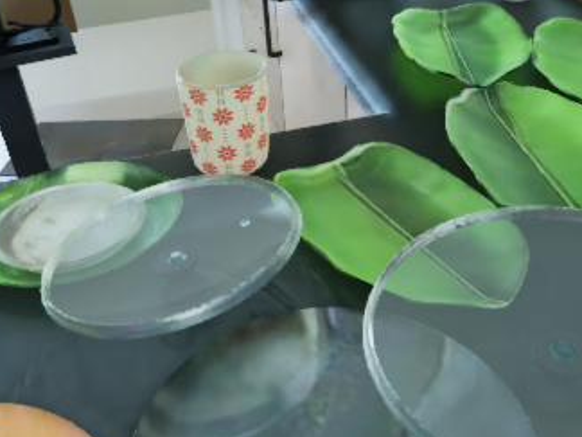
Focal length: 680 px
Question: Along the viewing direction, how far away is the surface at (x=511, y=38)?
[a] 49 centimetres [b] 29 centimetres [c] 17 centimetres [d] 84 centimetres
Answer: d

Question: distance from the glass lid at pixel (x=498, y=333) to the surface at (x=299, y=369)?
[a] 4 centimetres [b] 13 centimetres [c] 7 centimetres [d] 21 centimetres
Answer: b

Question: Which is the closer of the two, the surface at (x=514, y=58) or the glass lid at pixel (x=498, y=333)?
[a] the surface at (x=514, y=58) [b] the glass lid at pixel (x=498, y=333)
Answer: b

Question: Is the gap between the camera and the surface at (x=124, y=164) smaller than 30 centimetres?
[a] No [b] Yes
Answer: a

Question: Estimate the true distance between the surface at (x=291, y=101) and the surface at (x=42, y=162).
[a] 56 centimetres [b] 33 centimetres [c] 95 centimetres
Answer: a

